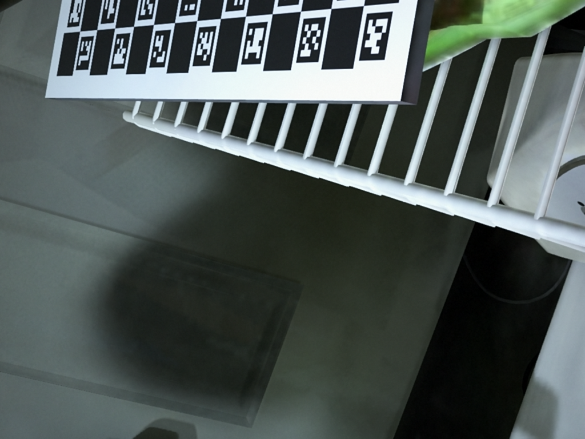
Measured from the camera, the spot at column 315, row 106 is 2.09 metres away.
Seen from the camera, the spot at column 552, row 298 lies at a depth of 2.41 metres.
The spot at column 229, row 350 and the spot at column 552, row 298 sit about 0.56 metres from each other.
